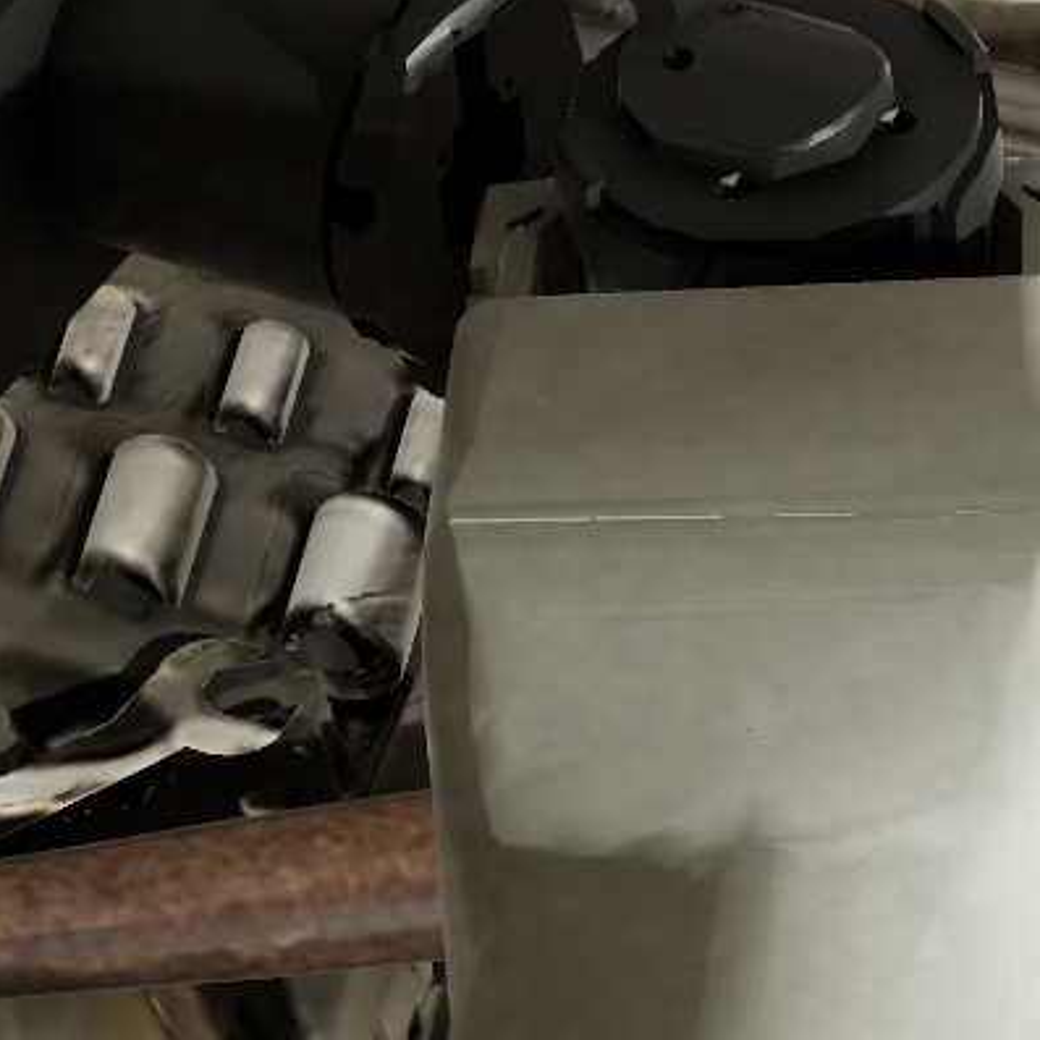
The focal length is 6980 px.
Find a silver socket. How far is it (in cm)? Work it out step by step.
Position in the image: (168, 517)
Edges: (97, 503), (201, 536)
Size in pixels = sqrt((201 - 97)**2 + (536 - 503)**2) = 109 px
Actual size ~ 2.0 cm
Distance = focal length * actual size / size in pixels = 6980 * 2.0 / 109 = 128.1 cm
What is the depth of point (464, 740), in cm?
93.2
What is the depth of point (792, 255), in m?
1.02
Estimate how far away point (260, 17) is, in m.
1.08
